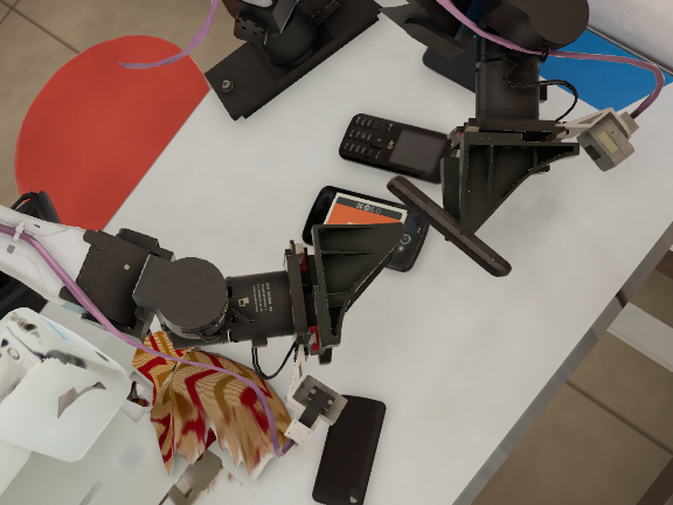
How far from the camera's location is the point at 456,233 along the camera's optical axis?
1.055 meters

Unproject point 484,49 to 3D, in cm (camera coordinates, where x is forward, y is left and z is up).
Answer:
(103.8, -13.1, 18.0)

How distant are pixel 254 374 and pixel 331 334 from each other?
0.259 m

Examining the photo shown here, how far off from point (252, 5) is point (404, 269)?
30.5cm

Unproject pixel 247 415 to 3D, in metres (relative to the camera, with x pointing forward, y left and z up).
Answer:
(1.149, 0.088, -0.160)

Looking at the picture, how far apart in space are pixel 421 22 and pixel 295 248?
22.6 centimetres

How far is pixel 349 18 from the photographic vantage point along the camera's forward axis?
128.9 centimetres

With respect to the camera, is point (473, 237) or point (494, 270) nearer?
point (473, 237)

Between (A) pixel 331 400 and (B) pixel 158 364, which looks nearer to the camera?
(A) pixel 331 400

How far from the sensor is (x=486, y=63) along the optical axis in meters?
1.035

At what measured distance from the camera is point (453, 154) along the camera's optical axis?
118.9 centimetres

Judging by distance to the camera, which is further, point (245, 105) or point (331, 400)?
point (245, 105)

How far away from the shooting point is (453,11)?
39.18 inches

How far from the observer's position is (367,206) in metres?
1.210

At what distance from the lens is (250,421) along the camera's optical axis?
1.149 metres

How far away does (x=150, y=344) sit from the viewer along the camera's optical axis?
1259 mm

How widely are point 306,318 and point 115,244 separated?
0.173 metres
